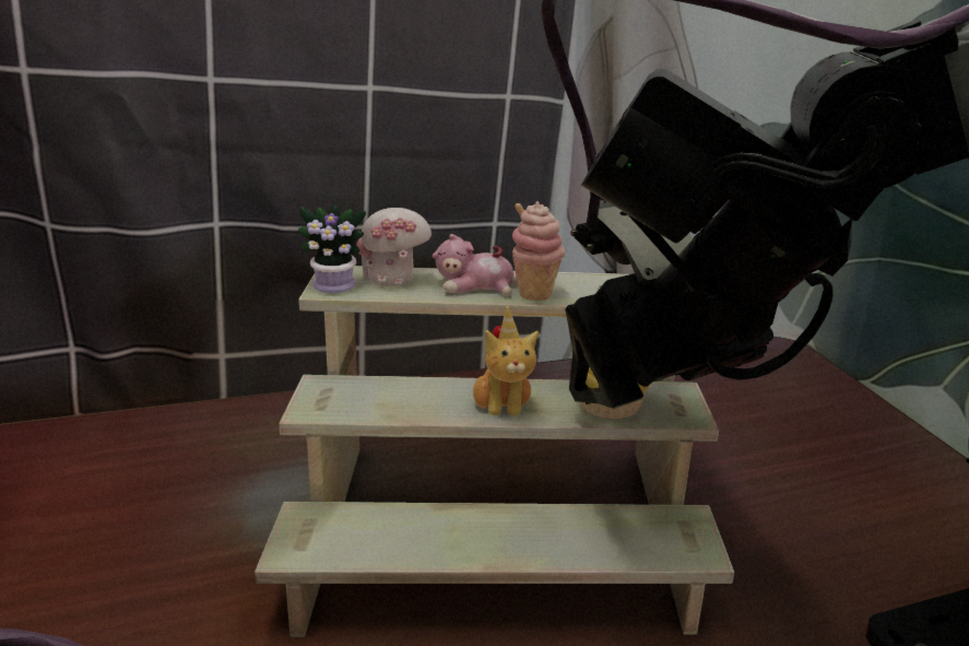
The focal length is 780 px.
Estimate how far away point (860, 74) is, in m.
0.344
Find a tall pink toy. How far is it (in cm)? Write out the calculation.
Position in the image: (536, 224)
Endpoints: (538, 201), (538, 300)
Apparent span = 300 - 201 = 99 px
Physical span ≈ 7.2 cm
Depth = focal length × physical span / apparent span = 780 × 7.2 / 99 = 56.7 cm
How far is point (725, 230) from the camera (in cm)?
39.6
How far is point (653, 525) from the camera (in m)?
0.524
